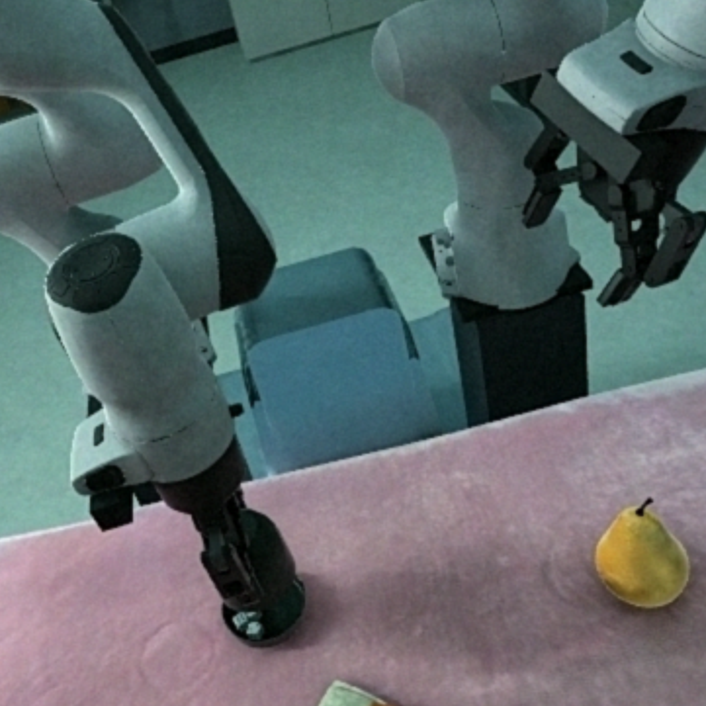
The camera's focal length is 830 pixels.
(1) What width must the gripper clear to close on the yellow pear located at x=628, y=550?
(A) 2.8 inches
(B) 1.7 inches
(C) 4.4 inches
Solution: A
